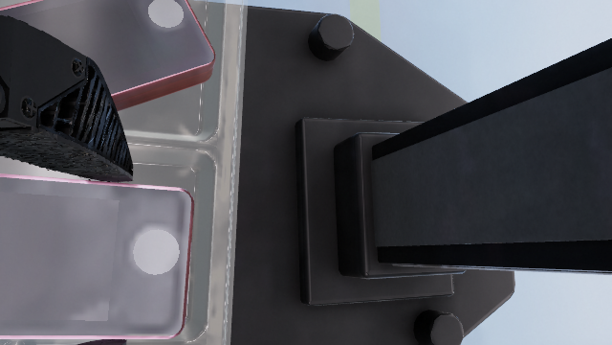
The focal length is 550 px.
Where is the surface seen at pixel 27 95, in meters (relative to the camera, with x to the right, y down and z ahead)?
(-0.064, -0.018, 0.127)

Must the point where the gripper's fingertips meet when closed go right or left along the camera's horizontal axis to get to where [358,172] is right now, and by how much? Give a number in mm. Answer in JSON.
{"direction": "right", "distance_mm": 129}

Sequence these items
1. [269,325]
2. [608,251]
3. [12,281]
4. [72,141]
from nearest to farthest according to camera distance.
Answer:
[72,141] → [12,281] → [608,251] → [269,325]

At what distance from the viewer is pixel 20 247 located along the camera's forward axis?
0.178 m

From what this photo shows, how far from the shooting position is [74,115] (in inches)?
5.73

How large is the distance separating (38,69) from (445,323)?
696 millimetres

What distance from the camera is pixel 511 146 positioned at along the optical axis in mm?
425

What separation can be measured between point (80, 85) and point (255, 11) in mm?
658

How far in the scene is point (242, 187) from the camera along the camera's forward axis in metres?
0.735

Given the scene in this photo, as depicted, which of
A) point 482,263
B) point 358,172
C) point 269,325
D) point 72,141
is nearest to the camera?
point 72,141

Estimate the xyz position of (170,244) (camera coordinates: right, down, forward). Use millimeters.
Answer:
(-47, 25, 192)

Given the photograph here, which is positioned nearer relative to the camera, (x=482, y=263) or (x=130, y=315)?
(x=130, y=315)

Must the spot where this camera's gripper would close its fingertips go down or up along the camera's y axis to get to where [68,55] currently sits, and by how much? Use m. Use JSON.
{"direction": "up", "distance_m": 0.061}

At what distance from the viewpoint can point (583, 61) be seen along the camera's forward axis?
0.360m

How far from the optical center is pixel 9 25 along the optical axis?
12.2cm

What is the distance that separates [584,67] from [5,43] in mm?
345

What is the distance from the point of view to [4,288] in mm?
175

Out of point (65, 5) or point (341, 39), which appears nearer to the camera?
point (65, 5)

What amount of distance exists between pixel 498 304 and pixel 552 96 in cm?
52.2

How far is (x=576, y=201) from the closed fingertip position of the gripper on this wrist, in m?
0.293

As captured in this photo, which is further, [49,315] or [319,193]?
[319,193]

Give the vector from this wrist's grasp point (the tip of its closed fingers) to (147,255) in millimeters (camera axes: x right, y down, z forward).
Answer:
(11, -2, -8)

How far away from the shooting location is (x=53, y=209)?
0.183 meters

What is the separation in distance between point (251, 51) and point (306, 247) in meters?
0.280

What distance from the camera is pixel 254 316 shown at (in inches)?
28.21

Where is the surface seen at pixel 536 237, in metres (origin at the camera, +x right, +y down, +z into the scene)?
(0.166, 0.046, 0.397)

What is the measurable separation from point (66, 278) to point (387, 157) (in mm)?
484
